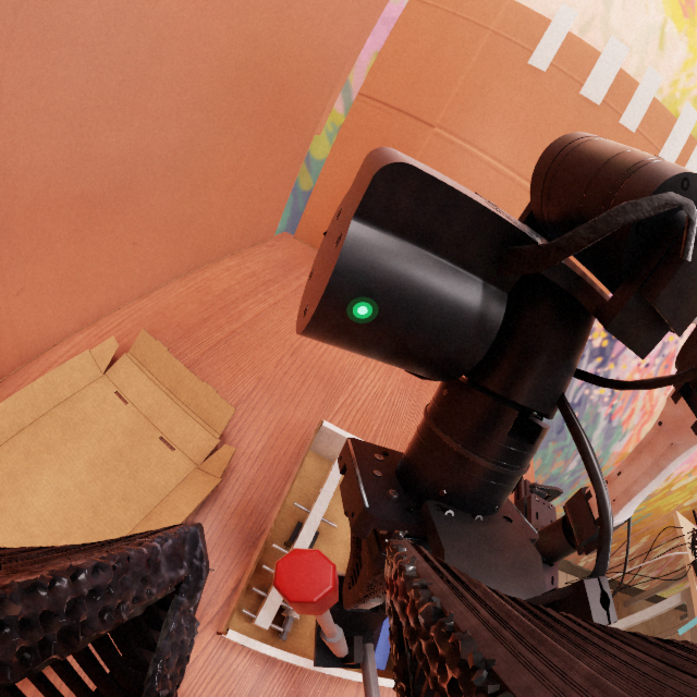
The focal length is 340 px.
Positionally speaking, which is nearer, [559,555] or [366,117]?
[559,555]

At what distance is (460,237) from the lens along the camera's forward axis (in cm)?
9.3

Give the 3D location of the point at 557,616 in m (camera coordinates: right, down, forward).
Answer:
(0.022, 0.028, 0.023)

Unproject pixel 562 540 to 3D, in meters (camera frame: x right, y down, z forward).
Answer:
(0.301, 0.271, 0.360)

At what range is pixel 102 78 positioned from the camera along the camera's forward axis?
0.667 ft

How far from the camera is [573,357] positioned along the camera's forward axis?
0.385 ft

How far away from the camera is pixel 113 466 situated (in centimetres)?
29.3

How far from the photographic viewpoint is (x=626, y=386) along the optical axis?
10.6 cm

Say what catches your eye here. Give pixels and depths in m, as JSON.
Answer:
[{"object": "white bar", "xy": [305, 539], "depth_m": 0.309}]

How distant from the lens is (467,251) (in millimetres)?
95

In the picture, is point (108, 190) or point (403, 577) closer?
point (403, 577)

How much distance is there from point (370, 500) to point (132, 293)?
517mm

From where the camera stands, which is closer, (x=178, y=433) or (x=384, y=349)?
(x=384, y=349)

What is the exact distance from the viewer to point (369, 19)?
1.645 ft

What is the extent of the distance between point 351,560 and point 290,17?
2.213 ft

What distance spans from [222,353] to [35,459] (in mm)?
311

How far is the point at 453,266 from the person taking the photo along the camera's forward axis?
9.8cm

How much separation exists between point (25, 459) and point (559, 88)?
1.113 m
